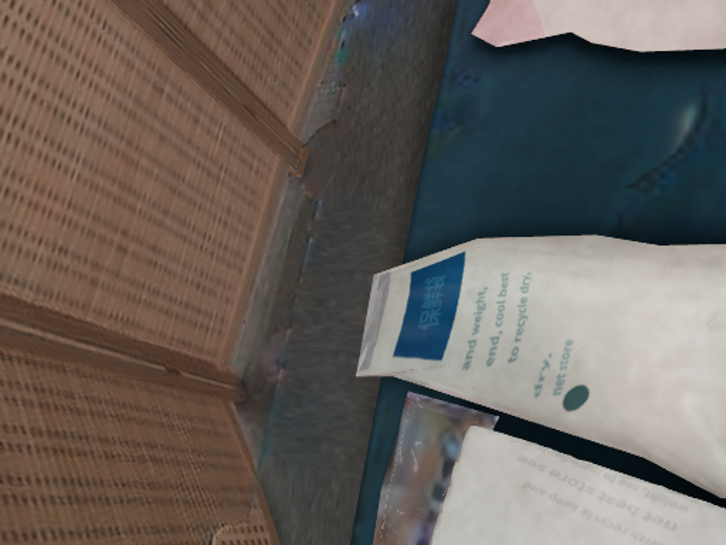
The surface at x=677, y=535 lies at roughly 9.1 inches from the camera.
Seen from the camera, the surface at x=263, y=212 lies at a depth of 49.4 inches.
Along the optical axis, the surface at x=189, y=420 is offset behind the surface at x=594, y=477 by 31.2 inches.
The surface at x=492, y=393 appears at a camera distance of 11.2 inches.
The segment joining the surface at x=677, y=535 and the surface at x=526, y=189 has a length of 6.8 inches.
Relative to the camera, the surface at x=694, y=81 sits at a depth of 12.3 inches.
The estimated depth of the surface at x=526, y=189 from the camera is 13.0 inches.
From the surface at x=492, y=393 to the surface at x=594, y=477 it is 2.2 inches.
